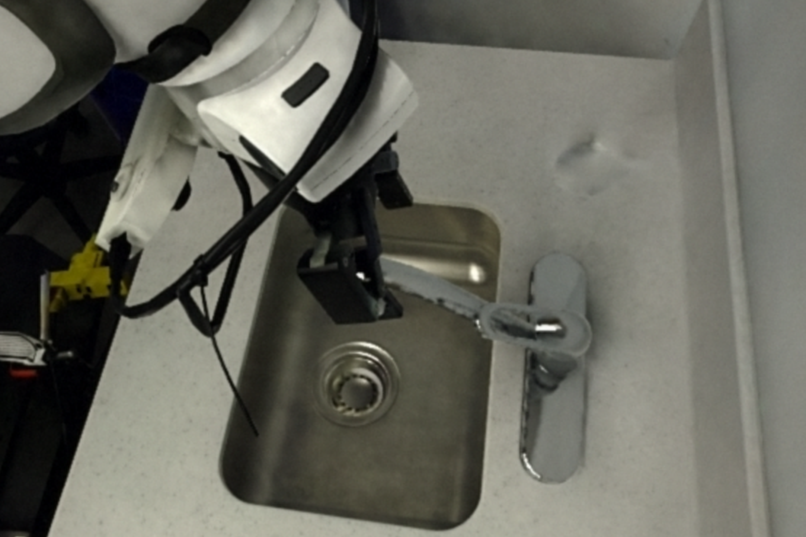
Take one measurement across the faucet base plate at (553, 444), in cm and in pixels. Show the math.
Real size ≈ 10.9 cm
Edge pixels: (548, 484), (554, 375)
Size in pixels = sqrt((554 - 548)^2 + (484 - 375)^2) = 109 px
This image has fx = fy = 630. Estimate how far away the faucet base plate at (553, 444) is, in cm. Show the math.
Depth = focal length * real size / size in pixels = 630 * 10.9 / 109 = 63.0 cm
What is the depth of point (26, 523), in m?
0.770
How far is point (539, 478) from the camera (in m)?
0.613
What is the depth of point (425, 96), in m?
0.820
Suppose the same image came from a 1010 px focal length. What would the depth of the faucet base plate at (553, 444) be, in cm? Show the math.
Depth = focal length * real size / size in pixels = 1010 * 10.9 / 109 = 101.0 cm
